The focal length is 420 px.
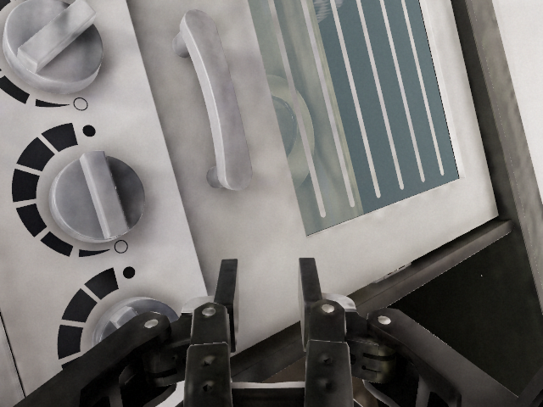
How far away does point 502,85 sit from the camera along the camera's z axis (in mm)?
452

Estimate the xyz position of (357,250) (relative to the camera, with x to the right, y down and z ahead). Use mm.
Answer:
(64, 35, 307)

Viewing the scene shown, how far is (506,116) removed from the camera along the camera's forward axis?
44.9 cm

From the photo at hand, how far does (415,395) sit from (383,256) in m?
0.20

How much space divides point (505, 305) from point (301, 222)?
0.30 metres

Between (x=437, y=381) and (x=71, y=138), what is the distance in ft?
0.59

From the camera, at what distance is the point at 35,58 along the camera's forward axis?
0.17m

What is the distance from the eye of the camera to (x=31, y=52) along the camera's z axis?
170 mm

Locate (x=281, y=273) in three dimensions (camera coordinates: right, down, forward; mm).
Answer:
(6, 45, 266)

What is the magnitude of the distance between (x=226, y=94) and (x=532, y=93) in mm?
393

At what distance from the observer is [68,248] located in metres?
0.19

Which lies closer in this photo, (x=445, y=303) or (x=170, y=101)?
(x=170, y=101)

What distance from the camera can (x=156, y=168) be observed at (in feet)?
0.71

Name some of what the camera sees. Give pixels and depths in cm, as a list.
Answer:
- hob knob (59, 41): 17.6 cm

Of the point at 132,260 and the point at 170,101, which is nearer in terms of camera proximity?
the point at 132,260

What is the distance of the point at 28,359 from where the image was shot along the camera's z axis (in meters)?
0.18

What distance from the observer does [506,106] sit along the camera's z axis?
1.478 feet

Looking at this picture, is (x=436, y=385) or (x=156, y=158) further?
(x=156, y=158)
